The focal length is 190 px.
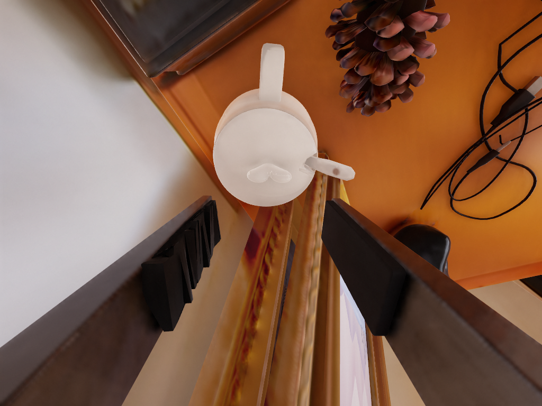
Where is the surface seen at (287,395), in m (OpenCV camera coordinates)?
(0.007, 0.075, 0.074)

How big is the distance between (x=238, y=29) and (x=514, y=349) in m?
0.20

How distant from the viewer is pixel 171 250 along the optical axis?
1.74 inches

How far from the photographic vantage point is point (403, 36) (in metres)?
0.11

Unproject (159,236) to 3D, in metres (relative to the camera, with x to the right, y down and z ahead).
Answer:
(-0.028, 0.008, 0.048)

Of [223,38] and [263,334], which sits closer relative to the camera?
[263,334]

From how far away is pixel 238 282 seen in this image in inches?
5.10

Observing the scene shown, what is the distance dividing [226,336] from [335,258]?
0.08 metres

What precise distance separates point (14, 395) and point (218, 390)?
0.324ft

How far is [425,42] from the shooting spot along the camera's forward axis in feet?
0.38

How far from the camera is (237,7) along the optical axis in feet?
0.34

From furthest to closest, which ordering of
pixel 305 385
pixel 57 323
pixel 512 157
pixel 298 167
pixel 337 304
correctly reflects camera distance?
pixel 512 157, pixel 298 167, pixel 337 304, pixel 305 385, pixel 57 323

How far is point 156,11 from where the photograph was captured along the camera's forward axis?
101mm

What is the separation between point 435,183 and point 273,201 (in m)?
0.23

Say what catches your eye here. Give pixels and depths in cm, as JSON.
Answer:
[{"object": "white spoon", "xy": [344, 171], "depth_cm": 11.8}, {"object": "white cup", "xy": [285, 100], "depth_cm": 13.4}, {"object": "brown pine cone", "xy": [368, 64], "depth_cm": 12.2}]

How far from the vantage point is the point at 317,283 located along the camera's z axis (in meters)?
0.11

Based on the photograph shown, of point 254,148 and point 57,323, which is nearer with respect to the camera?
point 57,323

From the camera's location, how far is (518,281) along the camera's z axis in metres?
0.51
